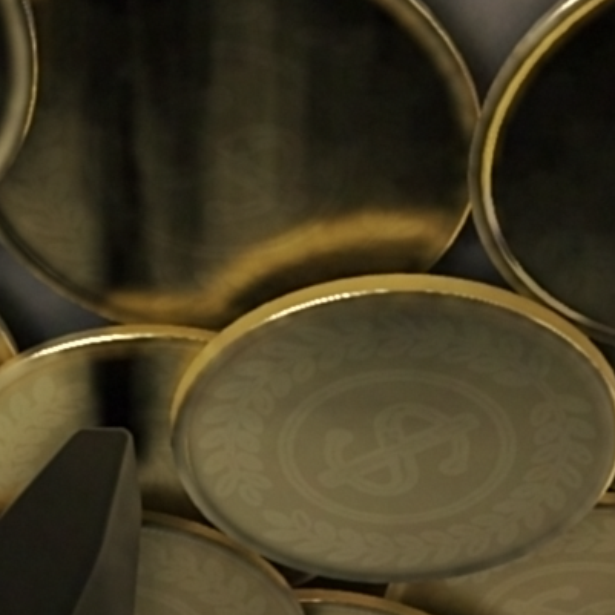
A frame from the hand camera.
Follow the gripper's pointing line: does it get within 2.4cm of point (542, 5)? (Y/N)
N
Sighting down the gripper, is point (508, 19) within 1cm of that line? (Y/N)
N
